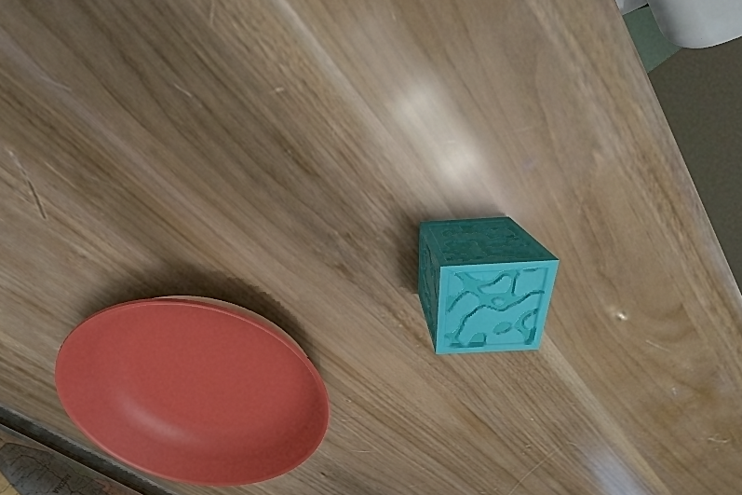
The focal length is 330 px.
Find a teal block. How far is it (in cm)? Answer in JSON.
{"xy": [489, 258], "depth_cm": 14.5}
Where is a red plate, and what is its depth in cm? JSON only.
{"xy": [139, 399], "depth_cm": 24.1}
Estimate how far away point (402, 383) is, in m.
0.241
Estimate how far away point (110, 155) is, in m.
0.170
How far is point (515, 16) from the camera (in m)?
0.143
